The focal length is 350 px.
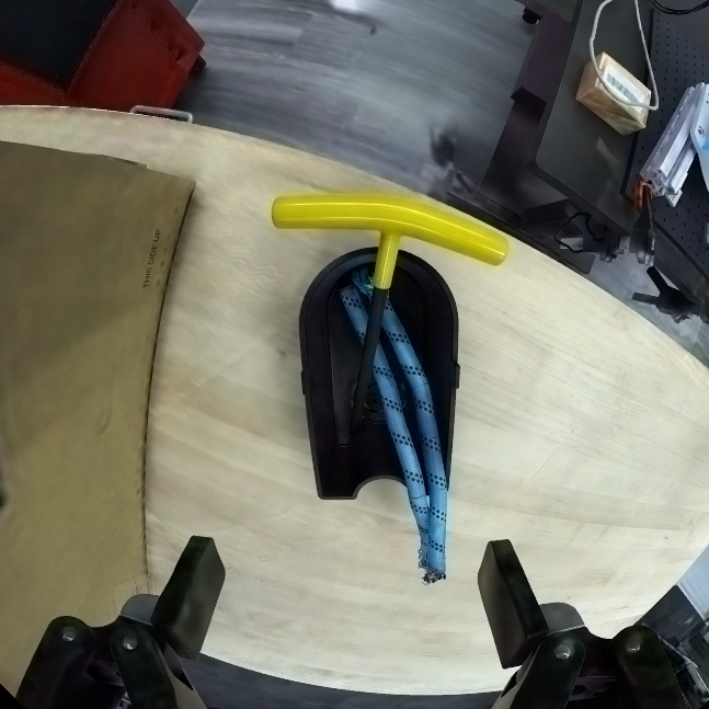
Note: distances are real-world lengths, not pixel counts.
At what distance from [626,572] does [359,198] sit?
2.168 feet

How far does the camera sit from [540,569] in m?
0.346

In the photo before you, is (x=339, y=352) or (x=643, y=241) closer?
(x=339, y=352)

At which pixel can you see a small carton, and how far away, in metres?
[620,121], 0.282 metres

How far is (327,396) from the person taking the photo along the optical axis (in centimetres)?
26.0

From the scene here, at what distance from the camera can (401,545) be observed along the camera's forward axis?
1.076 ft

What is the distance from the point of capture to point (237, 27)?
819 mm

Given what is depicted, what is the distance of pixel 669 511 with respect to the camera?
327 millimetres

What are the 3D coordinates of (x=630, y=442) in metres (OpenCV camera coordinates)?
(0.305, 0.102, 0.290)

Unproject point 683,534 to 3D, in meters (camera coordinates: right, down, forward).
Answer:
(0.569, 0.327, 0.348)

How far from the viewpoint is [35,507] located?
0.456ft

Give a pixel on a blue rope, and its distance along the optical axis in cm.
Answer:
[398,421], 22.9 cm

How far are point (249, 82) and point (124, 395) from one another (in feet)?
3.893

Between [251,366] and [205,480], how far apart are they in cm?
14.0

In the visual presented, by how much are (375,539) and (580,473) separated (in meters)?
0.229

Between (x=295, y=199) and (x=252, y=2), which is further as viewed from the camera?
(x=252, y=2)

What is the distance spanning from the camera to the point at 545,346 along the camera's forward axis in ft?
0.861

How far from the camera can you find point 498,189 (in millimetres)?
878

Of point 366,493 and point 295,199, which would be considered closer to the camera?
point 295,199

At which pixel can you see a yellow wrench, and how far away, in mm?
(350, 210), 162 mm
